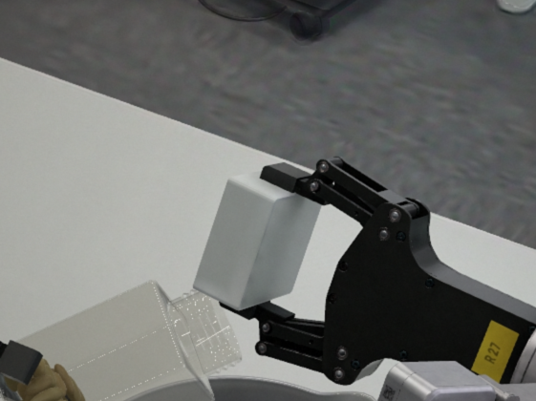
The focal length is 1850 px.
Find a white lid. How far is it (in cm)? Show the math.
Position in the image: (278, 240)
Endpoints: (234, 309), (277, 186)
Span in the image = √((277 - 234)² + (309 - 186)²) = 130 px
Actual span ≈ 6.0 cm
Distance from the camera = focal length × actual span / span in the image = 1850 × 6.0 / 130 = 85.4 cm
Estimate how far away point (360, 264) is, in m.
0.844
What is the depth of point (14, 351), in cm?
97.6
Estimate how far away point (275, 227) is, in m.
0.853
